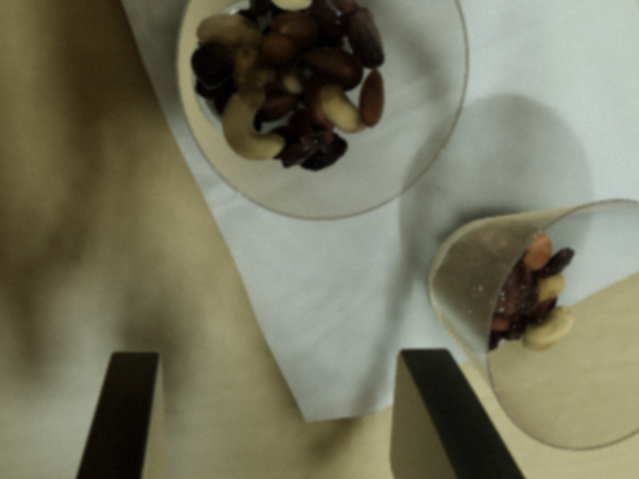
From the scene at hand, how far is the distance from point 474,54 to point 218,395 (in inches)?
6.80

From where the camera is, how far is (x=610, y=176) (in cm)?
32.7

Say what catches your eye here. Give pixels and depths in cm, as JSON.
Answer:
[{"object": "almond", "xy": [371, 103], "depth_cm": 23.4}, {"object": "clear plastic cup", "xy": [613, 291], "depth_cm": 29.8}, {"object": "cashew", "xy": [233, 130], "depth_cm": 22.7}]

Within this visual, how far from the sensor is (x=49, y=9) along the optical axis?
0.23 m

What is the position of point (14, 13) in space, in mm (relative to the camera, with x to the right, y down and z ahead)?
(-106, -79, 229)

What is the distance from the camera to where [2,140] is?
235 mm

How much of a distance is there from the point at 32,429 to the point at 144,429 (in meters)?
0.20

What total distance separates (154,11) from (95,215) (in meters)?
0.08

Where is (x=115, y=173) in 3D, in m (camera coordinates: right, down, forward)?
(-0.076, -0.024, 0.252)

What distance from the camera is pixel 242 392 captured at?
0.29 metres

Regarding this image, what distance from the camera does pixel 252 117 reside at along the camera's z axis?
23.0 cm

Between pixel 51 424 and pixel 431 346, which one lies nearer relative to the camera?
pixel 51 424

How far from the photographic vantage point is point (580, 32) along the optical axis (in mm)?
308

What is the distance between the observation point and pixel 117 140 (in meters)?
0.25

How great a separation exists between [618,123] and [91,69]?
0.736ft

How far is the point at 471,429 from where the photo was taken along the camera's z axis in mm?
87
